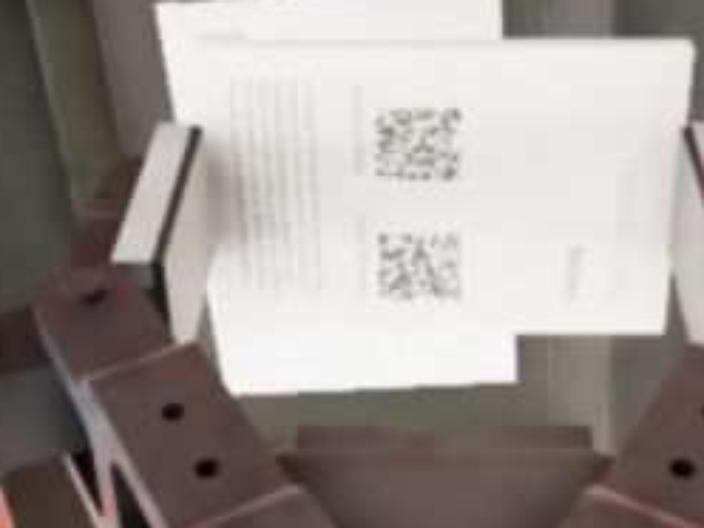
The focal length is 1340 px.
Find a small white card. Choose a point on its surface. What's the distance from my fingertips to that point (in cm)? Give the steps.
Where the fingertips would meet: pixel (441, 174), depth ≈ 20.3 cm
Small white card: pixel (415, 143), depth ≈ 19.5 cm
Forward = object depth - fingertip depth = 19.5 - 20.3 = -0.8 cm
Right of the fingertips ≈ -0.4 cm
Down from the fingertips ≈ -0.5 cm
Distance = √(forward² + right² + down²) = √((-0.8)² + (-0.4)² + (-0.5)²) = 1.0 cm
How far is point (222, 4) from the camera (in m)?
0.274
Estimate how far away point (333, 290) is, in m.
0.208
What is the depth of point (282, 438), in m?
0.336
